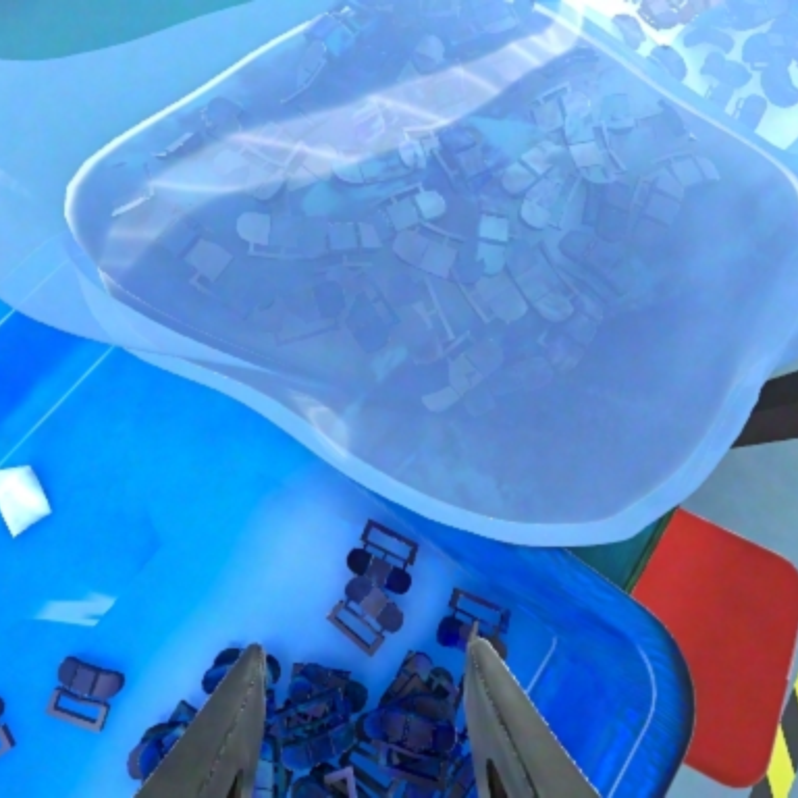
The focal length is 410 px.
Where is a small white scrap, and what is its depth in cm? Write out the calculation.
Pixel: (13, 489)
Opposite edges: (8, 470), (31, 523)
Apparent size = √((31 - 8)² + (523 - 470)²) = 58 px
Physical size ≈ 2.9 cm
Distance from the camera = focal length · physical size / apparent size = 410 · 2.9 / 58 = 20.5 cm
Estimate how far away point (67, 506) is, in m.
0.200
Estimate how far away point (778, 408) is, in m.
0.451
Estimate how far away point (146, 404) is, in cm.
21.2
